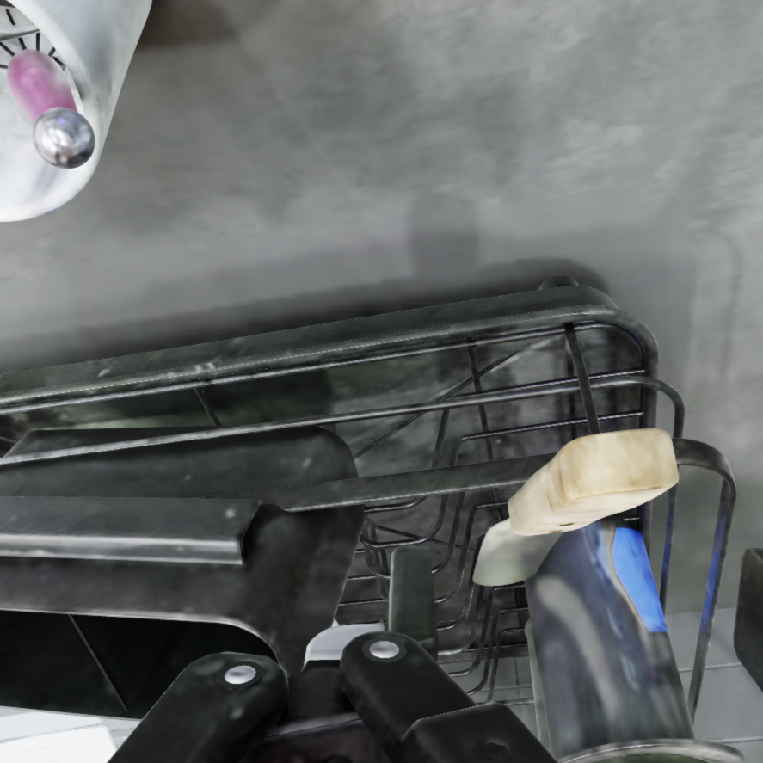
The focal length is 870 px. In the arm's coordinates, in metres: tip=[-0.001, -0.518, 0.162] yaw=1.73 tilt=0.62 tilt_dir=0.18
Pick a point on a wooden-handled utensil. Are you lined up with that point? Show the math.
Wooden-handled utensil: pixel (615, 483)
Going straight down, the gripper lands at: (501, 54)
Gap right in the picture ≈ 0.015 m
Gap up in the picture ≈ -0.013 m
Picture right, in the arm's axes = (cos(yaw), sin(yaw)) = (cos(1.73), sin(1.73)) = (-0.159, 0.987)
Picture up, in the arm's axes = (-sin(yaw), cos(yaw)) = (-0.987, -0.159)
Move = gap right × picture right + gap up × picture up = 0.015 × (-0.159, 0.987) + (-0.013) × (-0.987, -0.159) = (0.010, 0.017) m
Target = tip + move = (-0.001, -0.518) + (0.010, 0.017) = (0.009, -0.501) m
Length of the move = √(0.010² + 0.017²) = 0.01972 m
Lined up (within 0.02 m)? 0.01972 < 0.02, so yes
